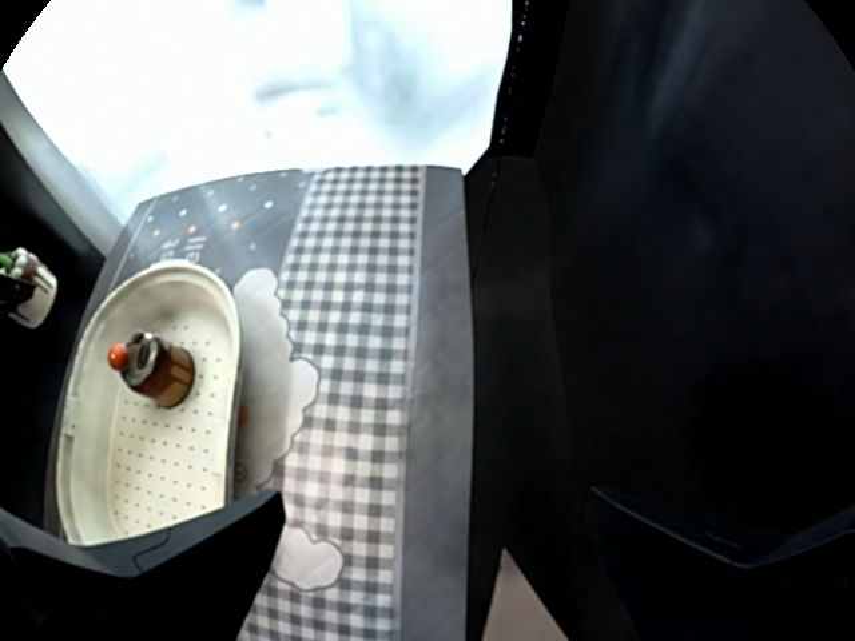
The hand is nearer to either the chocolate cake seen at (147, 357) or the cream cake seen at (46, 287), and that one is the chocolate cake.
The gap between the jaw tips and the point at (282, 347) is about 23.7cm.
Comparing distances from the fingertips to the point at (295, 554) and to the point at (289, 629), the shorter one belongs to the point at (295, 554).
